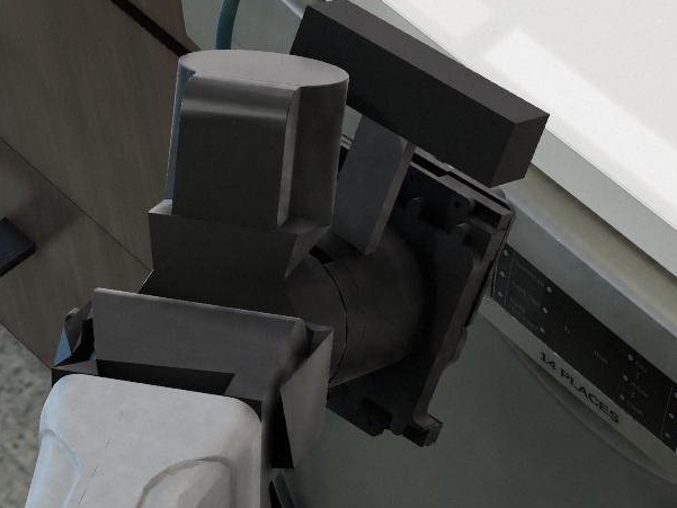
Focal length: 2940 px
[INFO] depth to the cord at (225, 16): 140cm
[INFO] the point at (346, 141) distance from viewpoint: 107cm
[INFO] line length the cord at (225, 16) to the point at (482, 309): 19cm
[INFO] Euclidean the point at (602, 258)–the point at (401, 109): 33cm
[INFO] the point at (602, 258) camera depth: 132cm
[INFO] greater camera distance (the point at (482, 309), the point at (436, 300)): the point at (482, 309)
